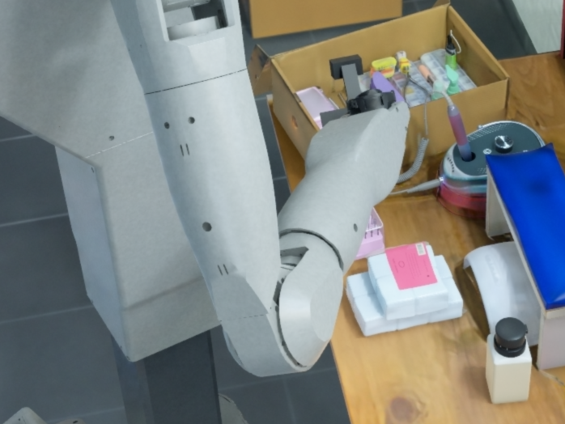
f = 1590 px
sensor-to-blue cushion stand near x=553, y=230 distance:
2.23 metres.
distance from camera to point x=263, y=348:
1.73 metres.
farther from viewpoint point x=303, y=93 vs point x=70, y=40:
Point x=303, y=93.
camera-to-point x=461, y=301 distance:
2.31 metres.
d(the white cotton pad pack near x=405, y=273, the blue cushion stand near x=553, y=230):
0.23 metres.
straight-line distance point x=151, y=131 to point x=303, y=93:
0.68 metres.
